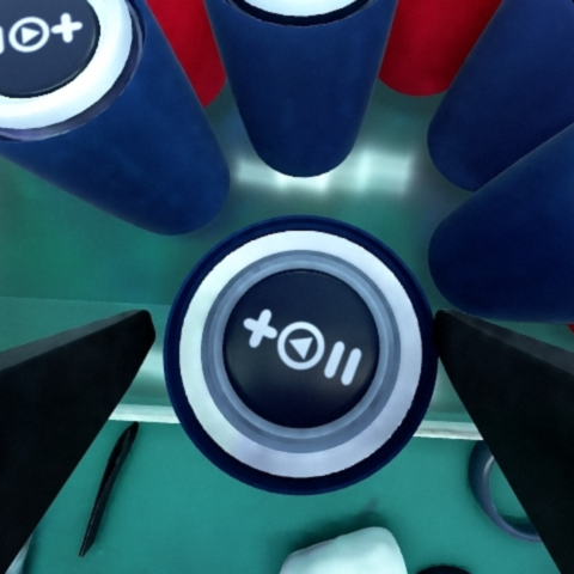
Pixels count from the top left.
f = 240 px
Q: How far off are the gripper fingertips from the ring near 529,533? Answer in a sentence.
A: The distance from the fingertips to the ring near 529,533 is 247 millimetres.
Q: how far till the fingertips are even with the spot at pixel 226,569
Answer in a sentence.
A: Along the tool axis, the spot at pixel 226,569 sits beyond the tool tip by 17 millimetres.
Q: If I wanted my jaws lined up with the spot at pixel 226,569, how far would I slide sideways? Answer in a sentence.
A: To be in line with the spot at pixel 226,569, the fingertips should slide 56 millimetres to the left.
Q: Can you tell me the distance from the gripper's fingers to the spot at pixel 154,145? Answer in a sentence.
A: From the end effector fingertips to the spot at pixel 154,145 it is 98 millimetres.
Q: Work out how much the end effector should move sideways and vertically to point at the spot at pixel 263,110. Answer in a sentence.
A: The end effector points straight at the spot at pixel 263,110 after shifting 18 millimetres to the left and 74 millimetres up.
